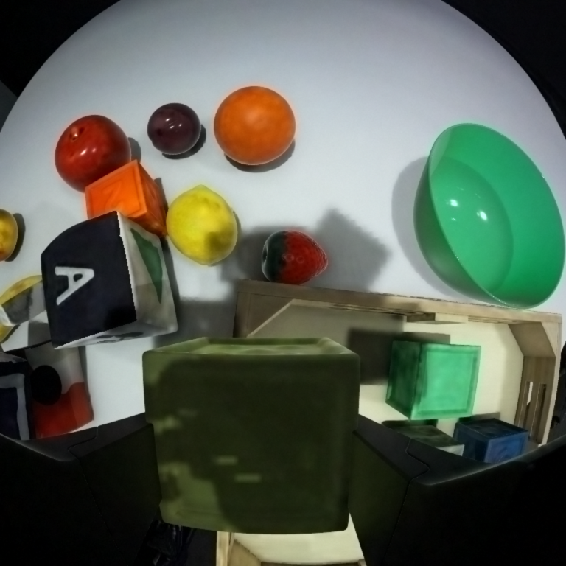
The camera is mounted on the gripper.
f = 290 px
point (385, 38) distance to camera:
29.6 cm.
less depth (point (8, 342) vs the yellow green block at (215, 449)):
The yellow green block at (215, 449).
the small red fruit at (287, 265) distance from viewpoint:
19.6 cm.
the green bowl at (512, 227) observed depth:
21.7 cm.
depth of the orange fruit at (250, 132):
19.3 cm.
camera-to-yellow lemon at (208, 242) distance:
19.6 cm.
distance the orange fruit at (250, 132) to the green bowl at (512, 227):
26.2 cm.
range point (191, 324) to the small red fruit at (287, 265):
9.8 cm.
